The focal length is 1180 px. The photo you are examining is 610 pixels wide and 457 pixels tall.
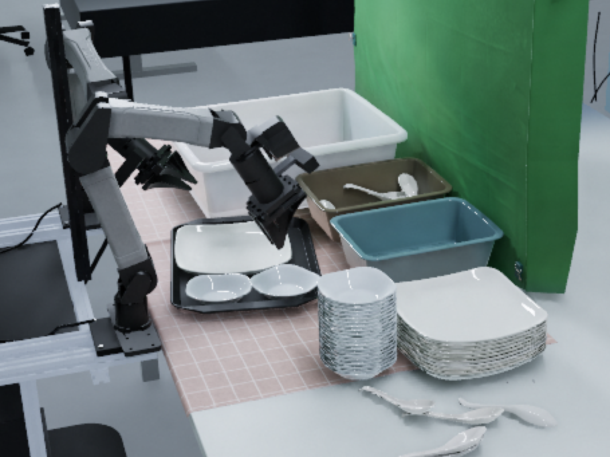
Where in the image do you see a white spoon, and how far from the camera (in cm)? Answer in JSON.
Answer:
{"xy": [440, 456], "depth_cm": 180.8}

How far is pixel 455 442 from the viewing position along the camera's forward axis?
182.7cm

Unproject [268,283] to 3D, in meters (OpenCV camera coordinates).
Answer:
(-0.071, 0.108, 2.336)

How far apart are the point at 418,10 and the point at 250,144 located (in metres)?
0.710

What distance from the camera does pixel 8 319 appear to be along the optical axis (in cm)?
235.1

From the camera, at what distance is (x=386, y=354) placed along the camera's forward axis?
2.017 m

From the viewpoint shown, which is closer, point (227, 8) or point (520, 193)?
point (520, 193)

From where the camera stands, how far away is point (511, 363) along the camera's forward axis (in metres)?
2.002

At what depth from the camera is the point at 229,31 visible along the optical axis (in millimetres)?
3459

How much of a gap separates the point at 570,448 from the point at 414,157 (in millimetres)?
1098

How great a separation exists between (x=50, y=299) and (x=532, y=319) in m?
0.993

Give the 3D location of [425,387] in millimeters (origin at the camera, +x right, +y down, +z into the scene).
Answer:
(204, 270, 1997)

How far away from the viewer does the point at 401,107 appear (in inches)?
111.29

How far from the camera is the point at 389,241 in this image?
8.110 ft

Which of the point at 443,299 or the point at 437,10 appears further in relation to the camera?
the point at 437,10

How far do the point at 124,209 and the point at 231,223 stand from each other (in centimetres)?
51.8

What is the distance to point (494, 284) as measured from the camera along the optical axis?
2.156 m
